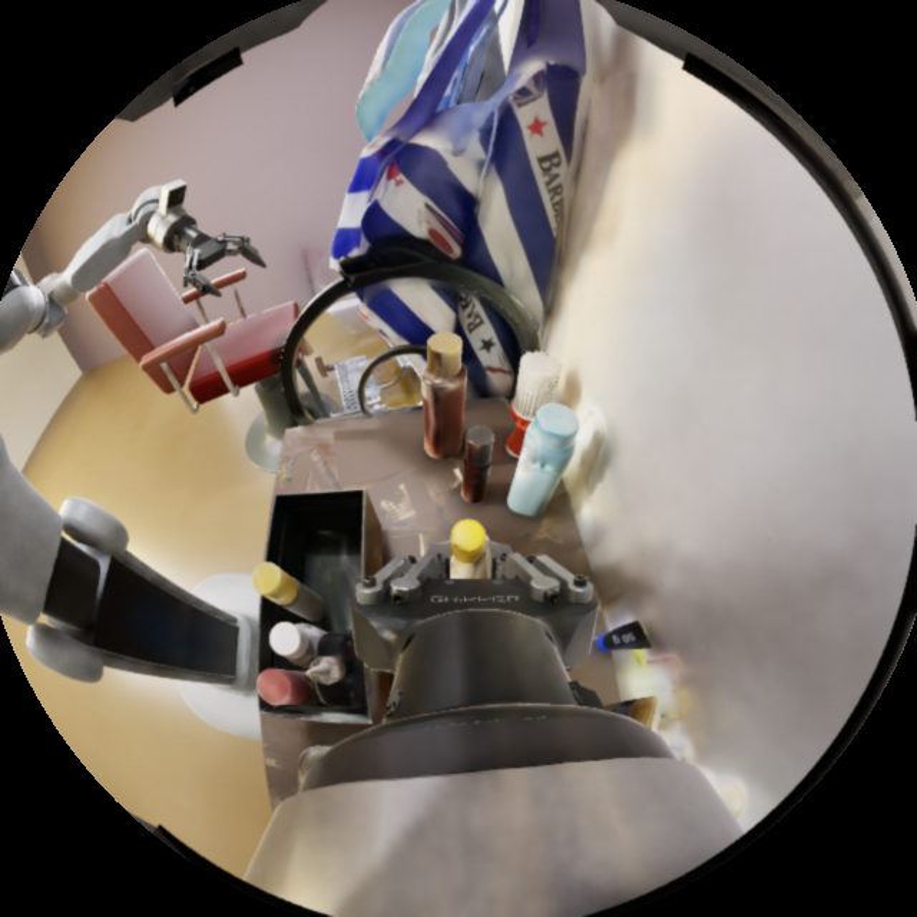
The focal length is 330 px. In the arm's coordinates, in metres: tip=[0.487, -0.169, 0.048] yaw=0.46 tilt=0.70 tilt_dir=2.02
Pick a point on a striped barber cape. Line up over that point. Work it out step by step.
Striped barber cape: pixel (489, 162)
Going straight down, the gripper lands at: (467, 545)
Gap right in the picture ≈ 0.019 m
Gap up in the picture ≈ 0.293 m
Picture right, in the arm's axes = (cos(yaw), sin(yaw)) = (cos(0.46), sin(0.46)) = (0.896, 0.444)
Picture up, in the arm's axes = (-sin(yaw), cos(yaw)) = (-0.444, 0.896)
Move = gap right * picture right + gap up * picture up = 0.019 * (0.896, 0.444) + 0.293 * (-0.444, 0.896) = (-0.113, 0.271) m
New position = tip + move = (0.487, -0.169) + (-0.113, 0.271) = (0.374, 0.102) m
Distance to move = sqrt((-0.113)^2 + 0.271^2) = 0.294 m
Lined up already (within 0.02 m)? 0.294 >= 0.02, so no
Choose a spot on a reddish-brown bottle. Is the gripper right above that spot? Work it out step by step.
Reddish-brown bottle: pixel (439, 394)
Going straight down, the gripper lands at: (467, 545)
Gap right in the picture ≈ -0.030 m
Gap up in the picture ≈ 0.194 m
Picture right, in the arm's axes = (cos(yaw), sin(yaw)) = (cos(0.46), sin(0.46)) = (0.896, 0.444)
Picture up, in the arm's axes = (-sin(yaw), cos(yaw)) = (-0.444, 0.896)
Move = gap right * picture right + gap up * picture up = -0.030 * (0.896, 0.444) + 0.194 * (-0.444, 0.896) = (-0.113, 0.161) m
New position = tip + move = (0.487, -0.169) + (-0.113, 0.161) = (0.374, -0.008) m
Distance to move = sqrt((-0.113)^2 + 0.161^2) = 0.197 m
Lined up (within 0.02 m)? 0.197 >= 0.02, so no
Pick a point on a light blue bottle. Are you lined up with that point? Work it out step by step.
Light blue bottle: pixel (527, 485)
Going straight down, the gripper lands at: (467, 545)
Gap right in the picture ≈ 0.071 m
Gap up in the picture ≈ 0.107 m
Picture right, in the arm's axes = (cos(yaw), sin(yaw)) = (cos(0.46), sin(0.46)) = (0.896, 0.444)
Picture up, in the arm's axes = (-sin(yaw), cos(yaw)) = (-0.444, 0.896)
Move = gap right * picture right + gap up * picture up = 0.071 * (0.896, 0.444) + 0.107 * (-0.444, 0.896) = (0.016, 0.127) m
New position = tip + move = (0.487, -0.169) + (0.016, 0.127) = (0.503, -0.042) m
Distance to move = sqrt(0.016^2 + 0.127^2) = 0.128 m
Lined up (within 0.02 m)? 0.128 >= 0.02, so no
